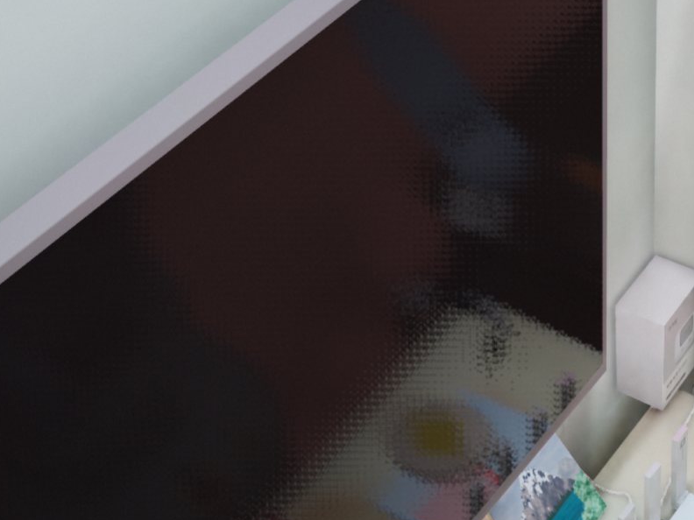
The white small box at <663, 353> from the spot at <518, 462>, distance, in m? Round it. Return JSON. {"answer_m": 0.4}
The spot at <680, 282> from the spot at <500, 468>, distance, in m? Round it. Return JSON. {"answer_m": 0.5}
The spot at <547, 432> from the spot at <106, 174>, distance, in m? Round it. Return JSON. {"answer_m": 0.8}
